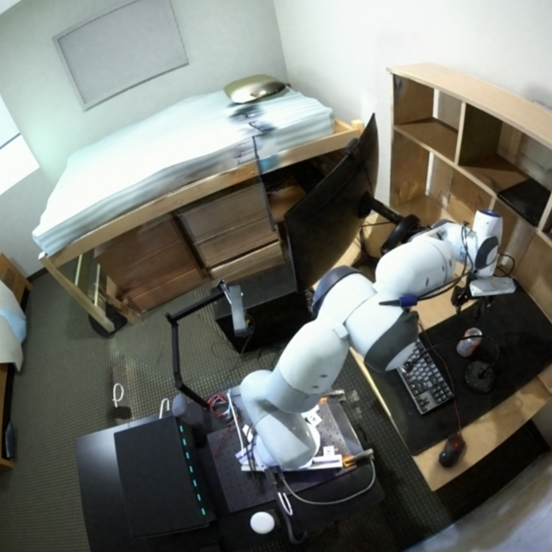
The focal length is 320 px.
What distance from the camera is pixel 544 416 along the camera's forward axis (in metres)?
1.12

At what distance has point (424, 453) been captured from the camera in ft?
2.72

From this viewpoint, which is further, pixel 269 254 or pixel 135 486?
pixel 269 254

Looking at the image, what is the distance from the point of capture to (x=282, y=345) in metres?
2.08

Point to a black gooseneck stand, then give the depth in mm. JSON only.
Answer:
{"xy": [476, 380], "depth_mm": 907}

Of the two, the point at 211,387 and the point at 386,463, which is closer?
the point at 386,463

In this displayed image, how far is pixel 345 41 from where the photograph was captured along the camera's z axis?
1.60 meters

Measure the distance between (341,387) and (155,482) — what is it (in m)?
1.25

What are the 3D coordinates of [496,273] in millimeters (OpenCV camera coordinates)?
(983, -13, 1165)

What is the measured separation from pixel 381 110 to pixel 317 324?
5.500 ft

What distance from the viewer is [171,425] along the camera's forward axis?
3.169ft

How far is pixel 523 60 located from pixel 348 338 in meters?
1.12

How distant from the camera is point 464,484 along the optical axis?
1239mm

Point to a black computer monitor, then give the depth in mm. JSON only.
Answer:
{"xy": [313, 237], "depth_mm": 985}

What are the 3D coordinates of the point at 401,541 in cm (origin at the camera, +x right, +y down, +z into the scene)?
(63.4, 139.4, 113.6)

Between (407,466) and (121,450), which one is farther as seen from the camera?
(407,466)

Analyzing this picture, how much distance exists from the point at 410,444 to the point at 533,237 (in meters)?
0.92

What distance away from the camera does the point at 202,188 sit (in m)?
1.84

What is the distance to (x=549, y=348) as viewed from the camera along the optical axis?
88.2 cm
